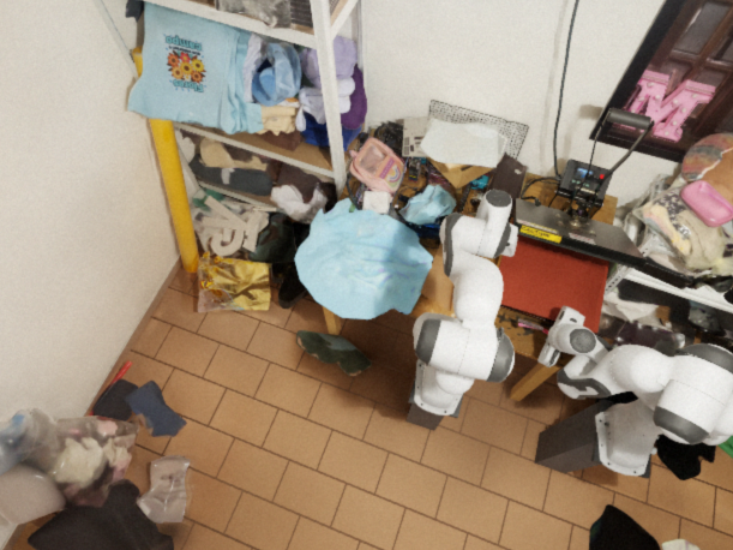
What's the camera's distance to the letter lamp near (659,84)? Reply in plain English.
Looks like 161cm.
Need to know the nearer one: the light blue cloth near (392,267) or pixel (222,290). Reply in plain English.
Pretty sure it's the light blue cloth near (392,267).
How much distance separates the camera from pixel (156,441)? Reply in plain English.
That's 237cm.
Estimate the distance from the camera to pixel (334,228). Reply in plain English.
I'd say 196cm.
Give me the range from the camera to pixel (274,280). Reply in plain English.
It's about 249cm away.
Tell me the distance from the viewpoint to pixel (486,315). Reply in plain English.
Close to 108cm.
For this image, determine the depth of pixel (157,71). Reply in plain English.
The camera is 191cm from pixel (157,71).
Pixel (637,538) is how far from the camera? Reply in plain English.
Somewhere near 212cm.
